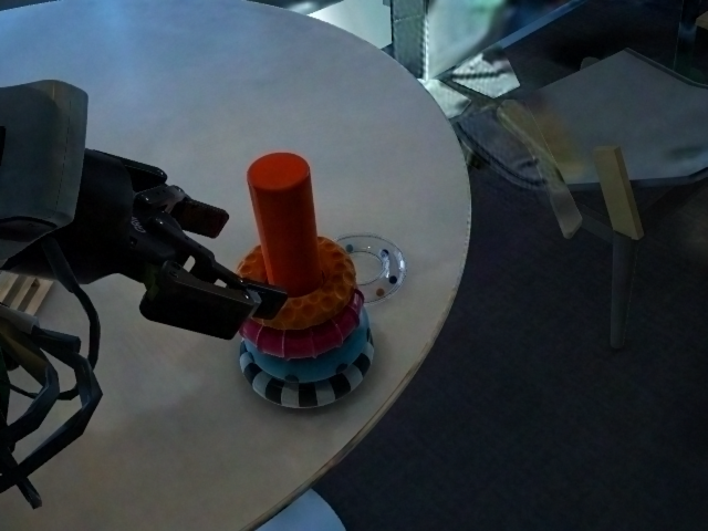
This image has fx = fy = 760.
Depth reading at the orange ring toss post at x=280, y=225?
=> Around 48.9 cm.
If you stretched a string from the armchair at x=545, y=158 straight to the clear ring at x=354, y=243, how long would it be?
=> Around 109.9 cm.
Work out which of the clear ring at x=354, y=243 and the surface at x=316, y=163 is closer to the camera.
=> The clear ring at x=354, y=243.
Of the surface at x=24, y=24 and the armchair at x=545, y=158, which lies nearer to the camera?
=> The surface at x=24, y=24.
